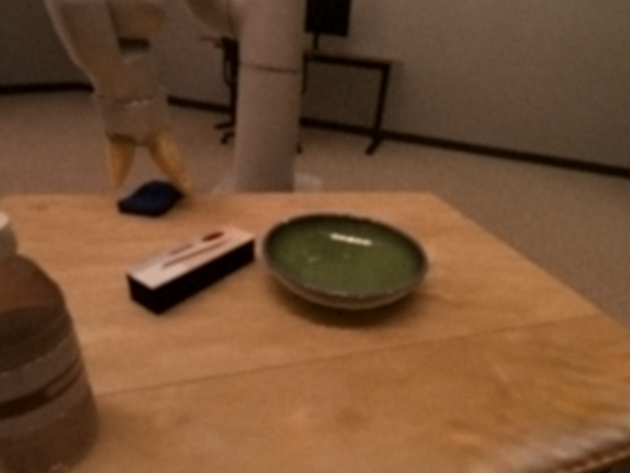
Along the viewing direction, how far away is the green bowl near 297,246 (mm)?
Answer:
about 503mm
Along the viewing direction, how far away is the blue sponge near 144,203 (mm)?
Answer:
about 587mm
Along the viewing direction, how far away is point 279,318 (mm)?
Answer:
about 397mm
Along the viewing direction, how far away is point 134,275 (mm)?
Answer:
about 383mm
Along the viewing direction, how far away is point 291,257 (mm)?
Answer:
about 483mm
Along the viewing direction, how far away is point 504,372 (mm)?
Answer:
about 344mm
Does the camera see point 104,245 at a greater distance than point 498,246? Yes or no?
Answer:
no
